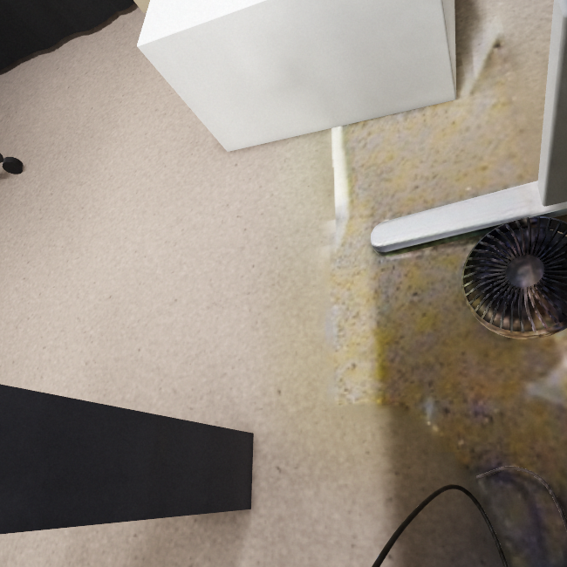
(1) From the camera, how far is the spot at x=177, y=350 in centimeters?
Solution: 103.0 centimetres
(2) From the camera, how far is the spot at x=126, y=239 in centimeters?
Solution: 127.8 centimetres
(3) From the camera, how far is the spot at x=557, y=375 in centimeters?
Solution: 63.1 centimetres
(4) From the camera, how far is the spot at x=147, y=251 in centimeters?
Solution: 121.8 centimetres
